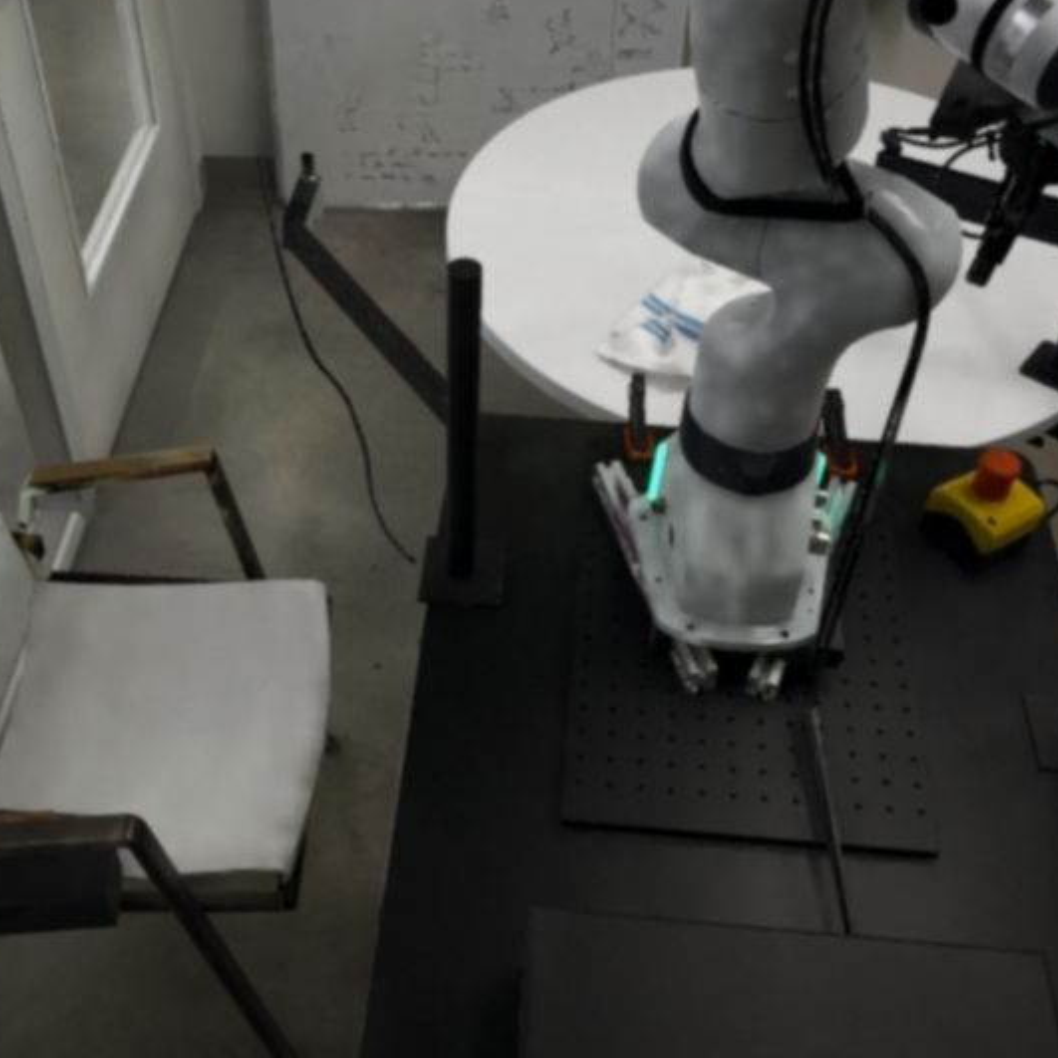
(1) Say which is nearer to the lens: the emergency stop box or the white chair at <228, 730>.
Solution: the emergency stop box
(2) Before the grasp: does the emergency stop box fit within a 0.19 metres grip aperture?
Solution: yep
